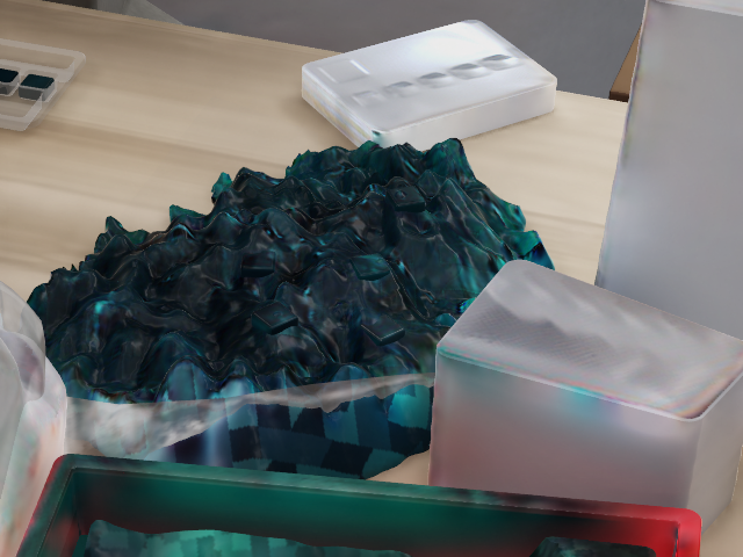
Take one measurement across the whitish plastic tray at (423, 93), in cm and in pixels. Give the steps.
Actual size ≈ 15.9 cm
Opposite edges: (325, 117), (533, 61)
Size in pixels = √((533 − 325)² + (117 − 61)²) = 215 px
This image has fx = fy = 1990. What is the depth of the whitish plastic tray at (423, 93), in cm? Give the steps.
Depth = focal length × actual size / size in pixels = 1990 × 15.9 / 215 = 147.2 cm
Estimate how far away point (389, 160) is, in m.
1.307
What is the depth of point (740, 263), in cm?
107.8
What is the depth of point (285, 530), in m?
1.034
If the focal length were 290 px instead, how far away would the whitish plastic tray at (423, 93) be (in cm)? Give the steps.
Depth = focal length × actual size / size in pixels = 290 × 15.9 / 215 = 21.4 cm
